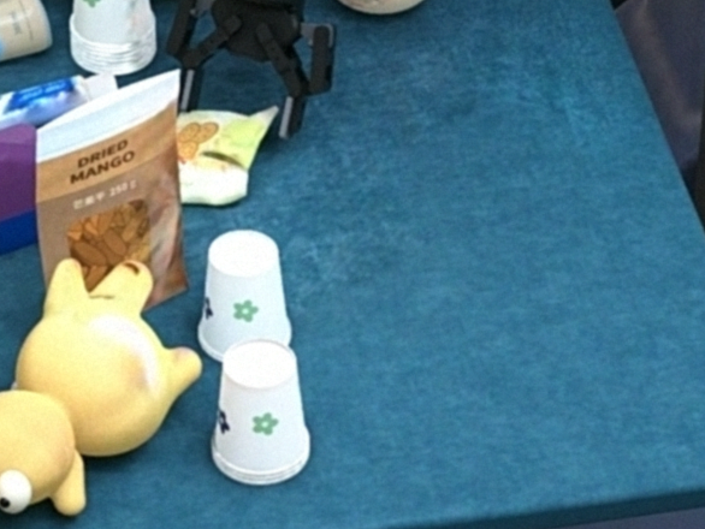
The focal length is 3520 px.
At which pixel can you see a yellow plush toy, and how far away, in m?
(31,444), 2.651 m

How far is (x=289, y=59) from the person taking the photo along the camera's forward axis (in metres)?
3.03

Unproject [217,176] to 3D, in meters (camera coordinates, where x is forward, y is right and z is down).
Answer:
(2.986, -0.115, -0.075)

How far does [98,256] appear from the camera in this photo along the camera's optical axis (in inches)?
111.17

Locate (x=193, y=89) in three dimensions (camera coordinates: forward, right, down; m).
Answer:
(3.039, -0.137, -0.151)

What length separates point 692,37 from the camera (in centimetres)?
327.7

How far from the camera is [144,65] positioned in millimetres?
3140

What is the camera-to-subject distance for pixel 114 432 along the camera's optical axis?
2710 mm

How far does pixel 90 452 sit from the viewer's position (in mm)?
2729

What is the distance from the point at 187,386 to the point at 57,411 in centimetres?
13.9

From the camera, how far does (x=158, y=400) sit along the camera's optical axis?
272.5 centimetres

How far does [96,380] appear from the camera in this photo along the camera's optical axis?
8.840ft

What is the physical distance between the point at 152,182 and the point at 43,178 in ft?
0.35

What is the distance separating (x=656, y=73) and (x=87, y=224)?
2.584 ft

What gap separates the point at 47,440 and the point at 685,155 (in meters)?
0.88
